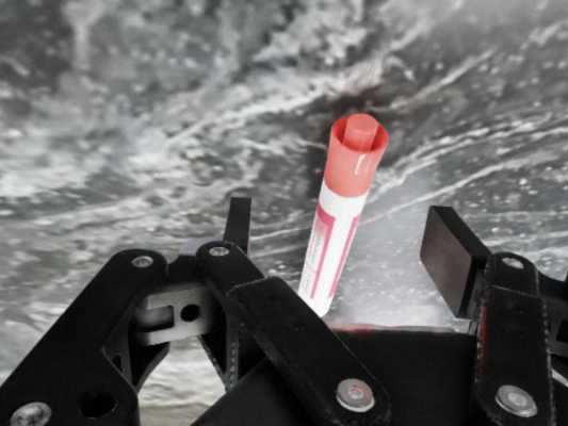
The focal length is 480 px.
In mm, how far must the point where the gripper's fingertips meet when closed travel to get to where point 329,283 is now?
49

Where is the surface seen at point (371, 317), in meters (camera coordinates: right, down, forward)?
(0.050, 0.060, 0.274)

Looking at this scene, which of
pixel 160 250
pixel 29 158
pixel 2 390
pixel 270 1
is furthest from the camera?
pixel 160 250

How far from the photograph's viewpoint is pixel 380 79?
0.151 m

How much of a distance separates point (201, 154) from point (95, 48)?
2.02 inches

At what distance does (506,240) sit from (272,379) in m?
0.165

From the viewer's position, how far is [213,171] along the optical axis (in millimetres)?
184

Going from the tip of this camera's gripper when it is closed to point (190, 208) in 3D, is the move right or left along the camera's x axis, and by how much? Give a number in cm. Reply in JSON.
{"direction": "left", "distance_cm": 5.8}

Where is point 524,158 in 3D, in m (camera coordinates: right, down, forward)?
(0.087, -0.020, 0.176)

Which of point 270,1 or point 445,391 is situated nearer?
point 445,391

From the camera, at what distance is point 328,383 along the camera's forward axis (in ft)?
0.251

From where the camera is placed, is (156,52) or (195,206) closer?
(156,52)

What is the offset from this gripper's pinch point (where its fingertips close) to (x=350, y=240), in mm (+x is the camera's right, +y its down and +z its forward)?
(8, 8, 17)

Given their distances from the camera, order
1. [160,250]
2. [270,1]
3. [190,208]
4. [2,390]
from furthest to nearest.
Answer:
[160,250] > [190,208] > [270,1] > [2,390]

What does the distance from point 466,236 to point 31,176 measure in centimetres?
16.1

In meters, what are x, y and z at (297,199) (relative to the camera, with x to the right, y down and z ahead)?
(0.006, -0.005, 0.196)

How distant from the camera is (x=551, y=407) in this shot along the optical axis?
7.6cm

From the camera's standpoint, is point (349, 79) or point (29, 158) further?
point (29, 158)

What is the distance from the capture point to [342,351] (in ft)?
0.274

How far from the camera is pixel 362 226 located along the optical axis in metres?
0.209

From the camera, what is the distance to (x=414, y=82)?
0.152 meters

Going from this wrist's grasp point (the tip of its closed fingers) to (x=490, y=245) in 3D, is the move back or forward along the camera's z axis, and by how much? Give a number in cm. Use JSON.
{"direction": "forward", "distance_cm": 4.4}

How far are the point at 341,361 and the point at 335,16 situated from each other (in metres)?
0.097

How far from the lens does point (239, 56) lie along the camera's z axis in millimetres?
145

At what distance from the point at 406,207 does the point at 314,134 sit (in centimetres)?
5.5

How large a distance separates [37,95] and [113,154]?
3.2 centimetres

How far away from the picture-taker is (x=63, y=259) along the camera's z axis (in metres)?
0.232
